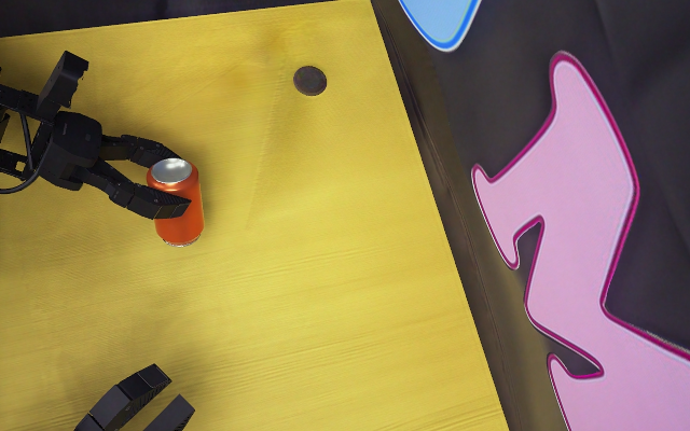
From the orange pop can seen at column 184, row 235, how far is point column 320, row 388? I need it in millimeters.
Answer:
Roughly 297 millimeters
Please tell me the depth of the orange pop can seen at column 184, row 235 as seen from the camera. I need it in millimeters.
Answer:
Roughly 917 millimeters
For this image, determine the depth of point column 363, row 102. I need it in millimeters.
Answer:
Roughly 1164 millimeters
